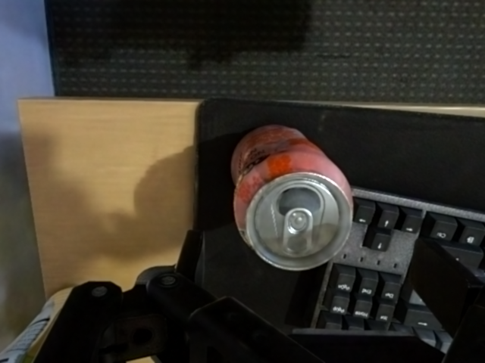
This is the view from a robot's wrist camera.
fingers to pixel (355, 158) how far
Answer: roughly 15.4 cm
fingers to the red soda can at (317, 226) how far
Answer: roughly 2.7 cm
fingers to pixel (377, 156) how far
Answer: roughly 16.2 cm
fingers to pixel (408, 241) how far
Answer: roughly 17.2 cm
